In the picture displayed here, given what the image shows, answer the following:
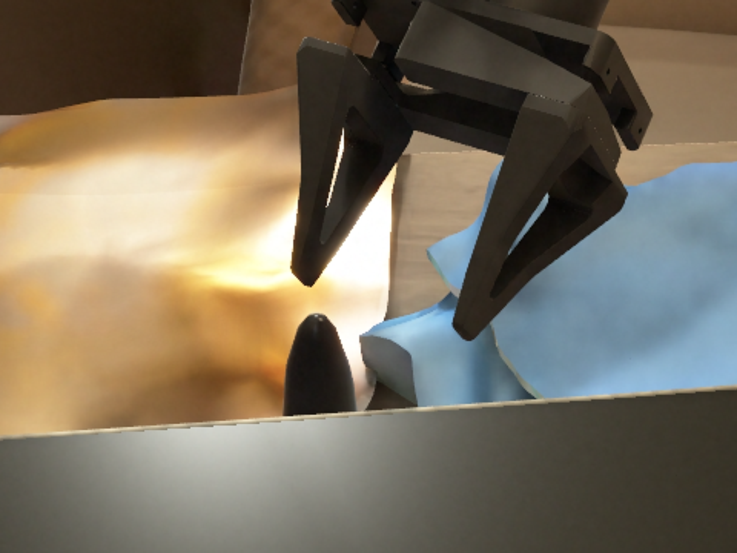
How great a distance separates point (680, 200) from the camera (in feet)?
3.157

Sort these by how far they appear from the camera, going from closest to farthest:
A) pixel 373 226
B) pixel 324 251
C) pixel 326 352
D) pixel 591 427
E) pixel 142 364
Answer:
1. pixel 591 427
2. pixel 326 352
3. pixel 324 251
4. pixel 142 364
5. pixel 373 226

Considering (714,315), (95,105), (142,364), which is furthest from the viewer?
(95,105)

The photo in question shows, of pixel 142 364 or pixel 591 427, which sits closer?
pixel 591 427

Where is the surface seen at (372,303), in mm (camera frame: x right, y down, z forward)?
(2, 12, 1066)

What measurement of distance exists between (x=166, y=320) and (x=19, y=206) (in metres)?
0.129

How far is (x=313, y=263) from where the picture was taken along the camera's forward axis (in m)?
0.791

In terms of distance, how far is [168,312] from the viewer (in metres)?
1.070

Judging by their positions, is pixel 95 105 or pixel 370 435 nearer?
pixel 370 435

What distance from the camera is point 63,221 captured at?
1137 millimetres

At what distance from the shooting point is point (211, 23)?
2159mm

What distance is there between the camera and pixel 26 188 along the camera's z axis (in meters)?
1.163

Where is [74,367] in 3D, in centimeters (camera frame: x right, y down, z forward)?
(-13.2, 4.1, 104.4)

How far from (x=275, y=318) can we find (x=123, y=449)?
54.4cm

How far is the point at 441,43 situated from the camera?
767 millimetres

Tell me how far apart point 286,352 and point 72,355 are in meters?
0.097

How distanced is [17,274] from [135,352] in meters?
0.090

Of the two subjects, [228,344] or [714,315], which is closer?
[714,315]

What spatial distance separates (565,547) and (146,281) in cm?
62.4

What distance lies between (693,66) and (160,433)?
128.4cm

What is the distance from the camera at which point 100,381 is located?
1.034 metres

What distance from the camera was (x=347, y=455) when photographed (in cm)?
51.4

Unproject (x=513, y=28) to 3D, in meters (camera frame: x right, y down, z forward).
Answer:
(0.047, -0.081, 0.760)
